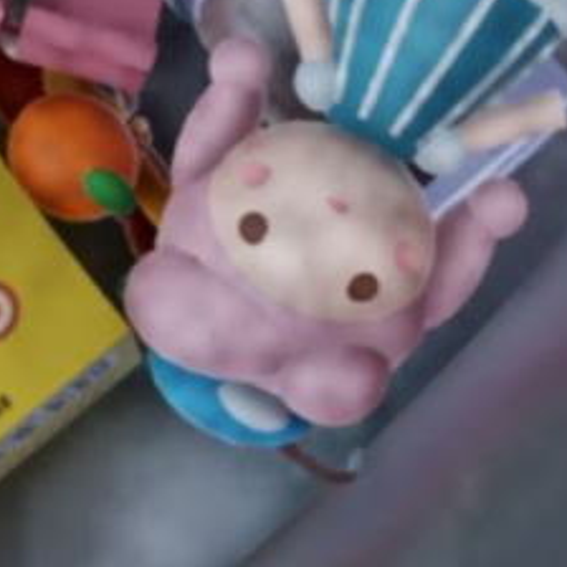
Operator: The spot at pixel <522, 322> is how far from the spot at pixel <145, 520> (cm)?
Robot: 6.0 centimeters
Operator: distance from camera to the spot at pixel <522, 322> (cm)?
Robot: 8.8 centimeters
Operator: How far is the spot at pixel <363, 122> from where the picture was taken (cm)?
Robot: 5.9 centimeters
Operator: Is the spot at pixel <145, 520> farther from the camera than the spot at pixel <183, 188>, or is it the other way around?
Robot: The spot at pixel <145, 520>
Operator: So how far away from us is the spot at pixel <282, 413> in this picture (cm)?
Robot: 6.8 centimeters
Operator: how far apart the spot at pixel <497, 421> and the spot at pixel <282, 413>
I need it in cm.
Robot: 2.4 centimeters
